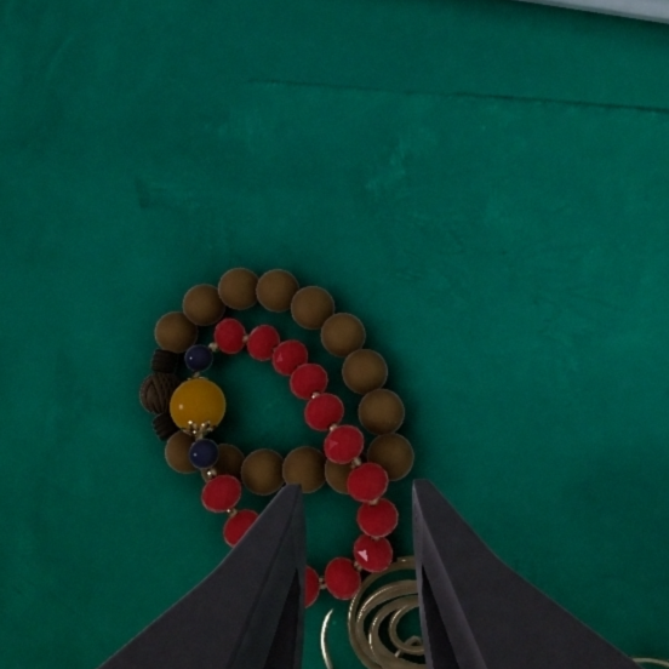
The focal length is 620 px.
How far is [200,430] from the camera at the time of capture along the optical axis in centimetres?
16.5

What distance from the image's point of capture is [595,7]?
0.16 meters

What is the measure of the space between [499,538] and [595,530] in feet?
0.08

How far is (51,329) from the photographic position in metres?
0.20

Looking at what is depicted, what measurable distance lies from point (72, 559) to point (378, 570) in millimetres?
94

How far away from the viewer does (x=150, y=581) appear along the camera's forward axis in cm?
17.9

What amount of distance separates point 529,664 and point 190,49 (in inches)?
7.81

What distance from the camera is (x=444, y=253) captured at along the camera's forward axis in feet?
0.56

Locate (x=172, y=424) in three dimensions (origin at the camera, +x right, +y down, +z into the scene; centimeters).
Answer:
(-4.5, 2.5, 17.5)

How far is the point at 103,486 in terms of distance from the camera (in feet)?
0.61

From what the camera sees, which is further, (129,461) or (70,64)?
(70,64)

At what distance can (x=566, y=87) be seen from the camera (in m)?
0.17

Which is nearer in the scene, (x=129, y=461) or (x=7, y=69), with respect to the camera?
(x=129, y=461)

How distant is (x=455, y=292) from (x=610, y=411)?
0.05m

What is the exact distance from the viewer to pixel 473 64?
0.570 ft

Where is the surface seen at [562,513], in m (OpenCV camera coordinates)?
(0.057, 0.045, 0.154)

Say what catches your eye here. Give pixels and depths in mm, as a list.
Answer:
- red bead bracelet [370,548]: 155 mm
- brown wooden bead bracelet [233,286]: 173 mm

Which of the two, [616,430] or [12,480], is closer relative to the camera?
[616,430]
